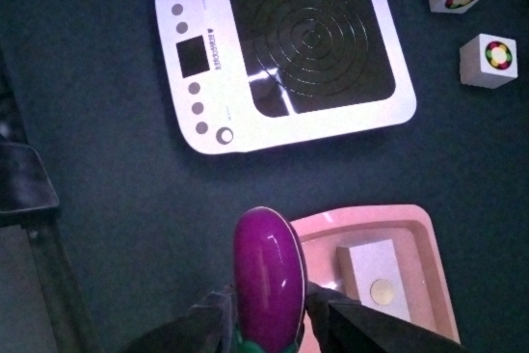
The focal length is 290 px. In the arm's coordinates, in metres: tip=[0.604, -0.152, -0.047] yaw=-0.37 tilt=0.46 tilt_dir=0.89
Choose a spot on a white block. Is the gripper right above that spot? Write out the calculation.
White block: pixel (492, 69)
Going straight down, the gripper lands at: (265, 284)
Offset right in the image ≈ 0.218 m
Offset up in the image ≈ 0.167 m
Image right, in the arm's axes = (cos(yaw), sin(yaw)) = (cos(-0.37), sin(-0.37)) = (0.932, -0.362)
Image up, in the arm's axes = (-sin(yaw), cos(yaw)) = (0.362, 0.932)
Move = offset right × image right + offset up × image up = 0.218 × (0.932, -0.362) + 0.167 × (0.362, 0.932) = (0.264, 0.077) m
Target = tip + move = (0.604, -0.152) + (0.264, 0.077) = (0.868, -0.075) m
Length of the move = √(0.264² + 0.077²) = 0.275 m
Lined up (within 0.02 m)? 0.275 ≥ 0.02, so no
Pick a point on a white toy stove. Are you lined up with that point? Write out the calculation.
White toy stove: pixel (236, 82)
Going straight down, the gripper lands at: (265, 284)
Offset right in the image ≈ -0.011 m
Offset up in the image ≈ 0.131 m
Image right, in the arm's axes = (cos(yaw), sin(yaw)) = (cos(-0.37), sin(-0.37)) = (0.932, -0.362)
Image up, in the arm's axes = (-sin(yaw), cos(yaw)) = (0.362, 0.932)
Move = offset right × image right + offset up × image up = -0.011 × (0.932, -0.362) + 0.131 × (0.362, 0.932) = (0.037, 0.126) m
Target = tip + move = (0.604, -0.152) + (0.037, 0.126) = (0.641, -0.026) m
Length of the move = √(0.037² + 0.126²) = 0.131 m
Lined up (within 0.02 m)? 0.131 ≥ 0.02, so no
